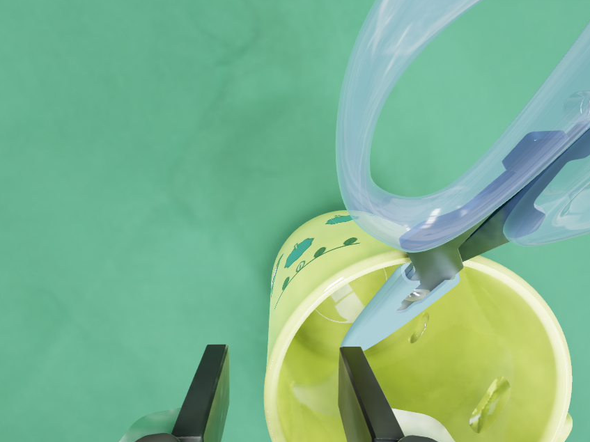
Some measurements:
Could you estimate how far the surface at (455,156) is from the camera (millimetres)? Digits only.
178
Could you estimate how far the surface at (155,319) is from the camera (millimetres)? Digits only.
181
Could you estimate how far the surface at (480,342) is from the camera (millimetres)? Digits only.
130
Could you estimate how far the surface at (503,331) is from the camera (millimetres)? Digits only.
116
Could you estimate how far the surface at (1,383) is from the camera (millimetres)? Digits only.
180
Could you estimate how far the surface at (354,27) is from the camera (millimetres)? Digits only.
164
